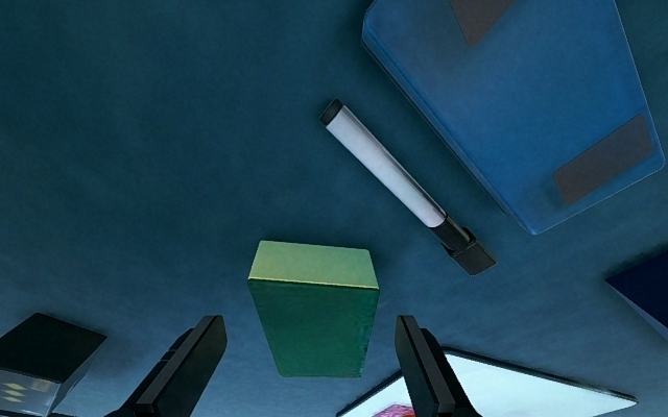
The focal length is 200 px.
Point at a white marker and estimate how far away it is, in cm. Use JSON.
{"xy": [434, 216], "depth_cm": 9.5}
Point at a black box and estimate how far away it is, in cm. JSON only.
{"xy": [68, 351], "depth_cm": 15.5}
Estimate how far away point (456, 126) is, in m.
0.06
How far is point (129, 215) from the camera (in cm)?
11.0
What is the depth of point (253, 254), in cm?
12.5
